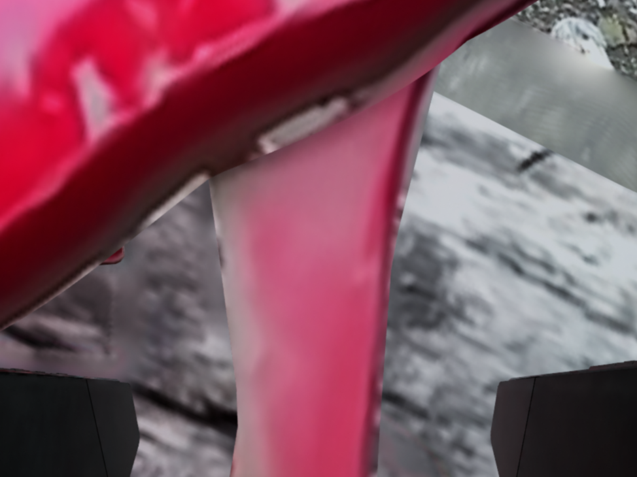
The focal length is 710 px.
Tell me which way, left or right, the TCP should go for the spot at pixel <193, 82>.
left
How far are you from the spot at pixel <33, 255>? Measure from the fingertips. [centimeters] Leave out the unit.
6.1
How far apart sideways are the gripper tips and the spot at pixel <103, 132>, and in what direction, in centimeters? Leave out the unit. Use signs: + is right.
-3.9
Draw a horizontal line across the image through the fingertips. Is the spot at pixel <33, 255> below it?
no
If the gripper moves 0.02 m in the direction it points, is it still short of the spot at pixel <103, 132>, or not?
yes
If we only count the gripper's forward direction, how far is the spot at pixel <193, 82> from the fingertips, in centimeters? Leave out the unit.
4.6
